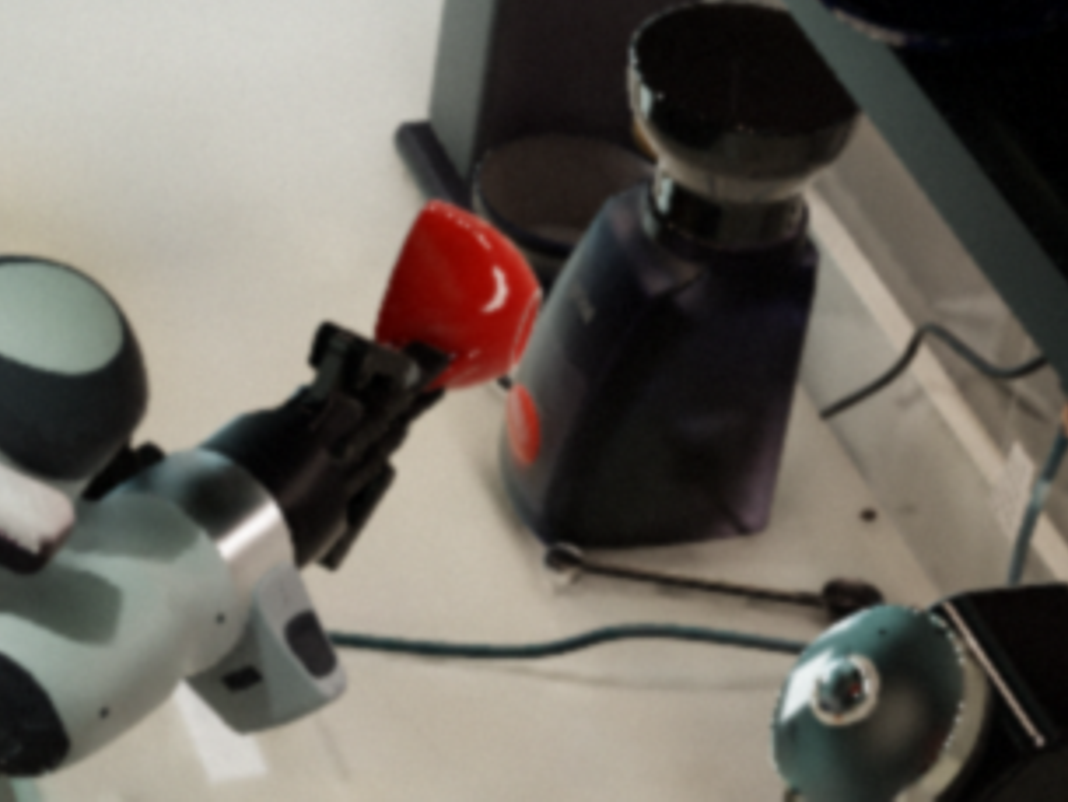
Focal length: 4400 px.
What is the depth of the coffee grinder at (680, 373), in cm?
264.0
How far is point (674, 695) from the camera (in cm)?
256.9
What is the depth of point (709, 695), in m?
2.571
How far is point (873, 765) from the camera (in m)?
2.293
